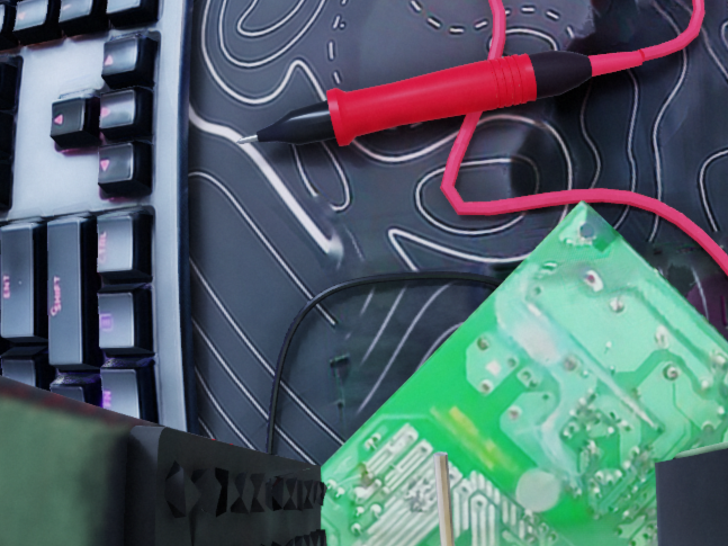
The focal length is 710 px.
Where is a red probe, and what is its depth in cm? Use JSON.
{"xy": [510, 72], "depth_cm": 22.2}
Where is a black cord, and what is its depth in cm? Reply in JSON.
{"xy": [271, 417], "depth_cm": 22.2}
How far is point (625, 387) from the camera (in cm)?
18.1
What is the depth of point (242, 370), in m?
0.228
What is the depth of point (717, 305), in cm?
23.1
